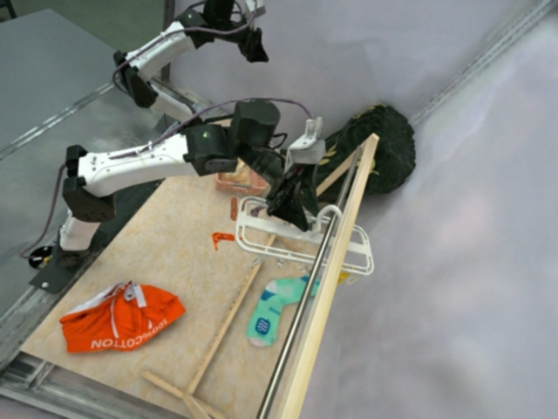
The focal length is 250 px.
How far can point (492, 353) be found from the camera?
1.320ft

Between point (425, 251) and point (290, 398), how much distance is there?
0.530 m

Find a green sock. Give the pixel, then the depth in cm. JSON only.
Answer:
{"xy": [259, 333], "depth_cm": 83.8}

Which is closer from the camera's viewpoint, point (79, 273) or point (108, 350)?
point (108, 350)

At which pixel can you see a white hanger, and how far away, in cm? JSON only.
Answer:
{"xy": [297, 235], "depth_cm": 51.6}

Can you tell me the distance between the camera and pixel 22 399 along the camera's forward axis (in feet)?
1.938

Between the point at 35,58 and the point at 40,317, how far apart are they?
1029 mm

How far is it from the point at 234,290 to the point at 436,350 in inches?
24.03

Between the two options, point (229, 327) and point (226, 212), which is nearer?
point (229, 327)

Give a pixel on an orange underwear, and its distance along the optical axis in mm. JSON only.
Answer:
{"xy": [105, 319], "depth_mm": 674}

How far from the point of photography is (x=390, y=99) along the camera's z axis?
0.993 meters

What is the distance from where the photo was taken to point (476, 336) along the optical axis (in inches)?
17.11

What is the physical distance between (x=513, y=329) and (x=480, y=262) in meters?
0.135

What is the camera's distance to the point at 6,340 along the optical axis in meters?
0.618

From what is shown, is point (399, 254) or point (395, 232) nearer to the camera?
point (399, 254)

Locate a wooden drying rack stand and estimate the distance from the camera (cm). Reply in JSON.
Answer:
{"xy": [296, 378], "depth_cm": 26.3}

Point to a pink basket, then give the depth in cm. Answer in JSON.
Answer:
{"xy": [229, 183], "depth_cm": 98.3}

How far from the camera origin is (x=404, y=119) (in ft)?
3.284

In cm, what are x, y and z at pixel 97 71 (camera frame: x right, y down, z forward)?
(-81.2, -61.7, 110.7)

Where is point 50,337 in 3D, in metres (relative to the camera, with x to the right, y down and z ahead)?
(-0.582, 0.325, 0.631)

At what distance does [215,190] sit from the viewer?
103.1 centimetres

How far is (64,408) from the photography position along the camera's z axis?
2.007ft
